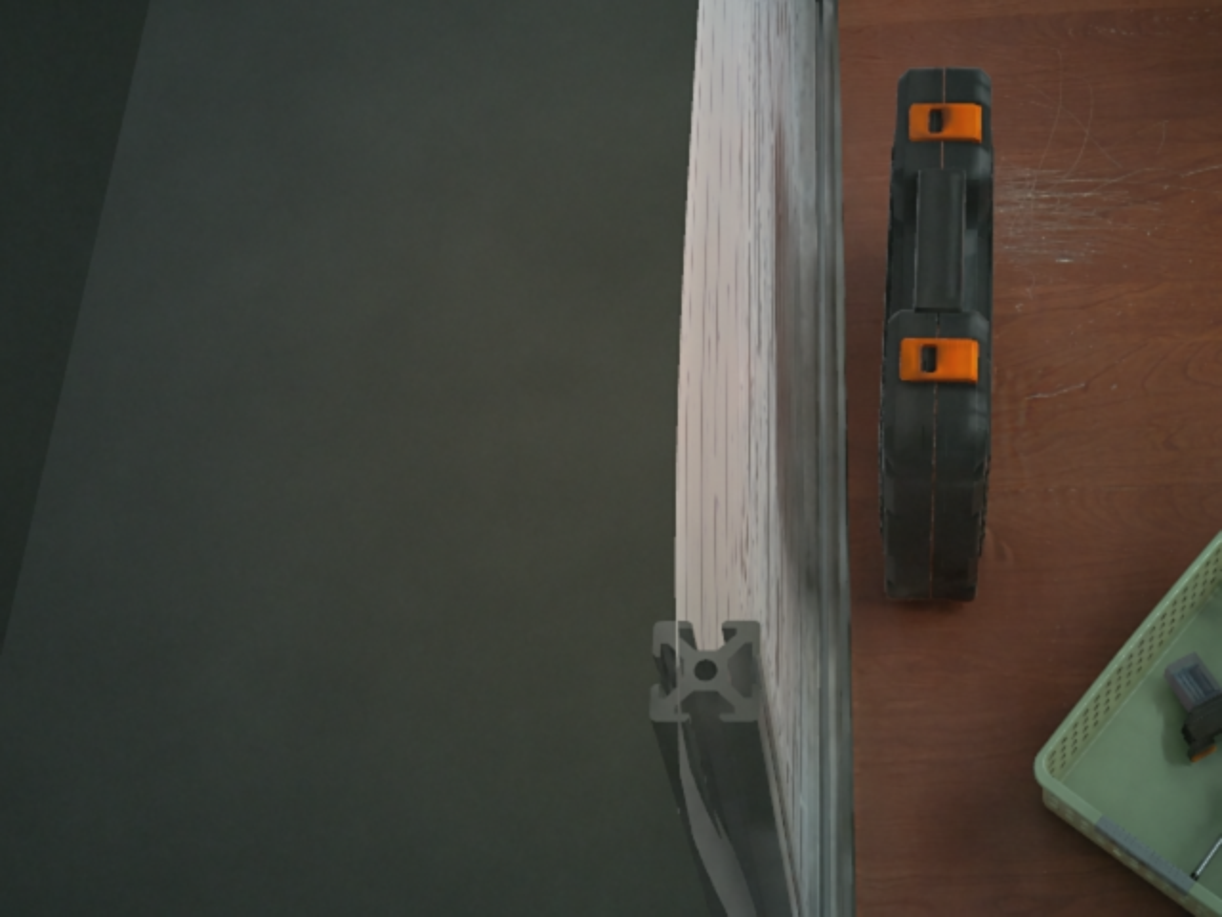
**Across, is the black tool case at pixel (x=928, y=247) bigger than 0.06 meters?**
yes

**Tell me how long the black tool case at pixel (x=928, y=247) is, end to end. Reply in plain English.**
The real-world length of the black tool case at pixel (x=928, y=247) comes to approximately 0.40 meters.

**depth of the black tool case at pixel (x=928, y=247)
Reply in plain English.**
The distance between the lens and the black tool case at pixel (x=928, y=247) is 1.49 meters.

